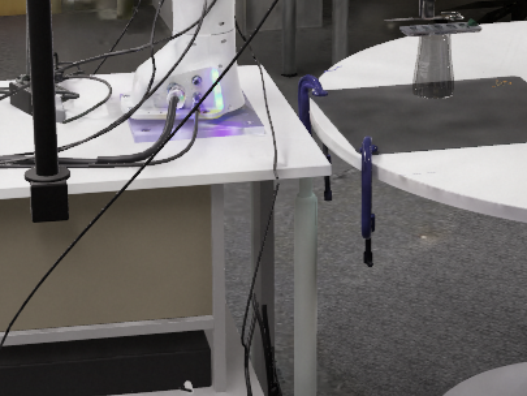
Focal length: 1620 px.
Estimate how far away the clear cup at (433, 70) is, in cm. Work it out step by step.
Actual size ≈ 12.1 cm
Edge pixels: (433, 35), (433, 99)
Size in the image = 99 - 35 = 64 px
Distance from the camera = focal length * actual size / size in the image = 1620 * 12.1 / 64 = 306.3 cm
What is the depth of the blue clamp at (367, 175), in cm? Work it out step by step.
Actual size ≈ 17.6 cm
Edge pixels: (364, 238), (369, 135)
Size in the image = sqrt((369 - 364)^2 + (238 - 135)^2) = 103 px
Distance from the camera = focal length * actual size / size in the image = 1620 * 17.6 / 103 = 276.8 cm
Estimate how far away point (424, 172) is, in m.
2.695
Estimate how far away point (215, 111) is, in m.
2.838
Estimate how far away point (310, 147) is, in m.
2.743
